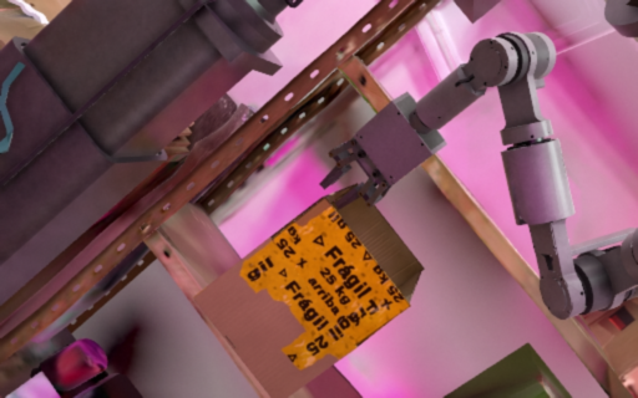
nearest pick (the brown metal shelf rack at (204, 249), the point at (350, 292)):
the point at (350, 292)
nearest pick (the rounded purple-red container at (91, 362), the point at (391, 10)):
the point at (391, 10)
nearest pick (the point at (383, 258), the brown cardboard box at (322, 277)):
the brown cardboard box at (322, 277)
nearest pick (the point at (21, 291), the point at (112, 92)):
the point at (112, 92)
3D distance between the point at (21, 291) and the brown cardboard box at (322, 277):
0.81 m
the point at (30, 320) depth from viewpoint:
1.29 m
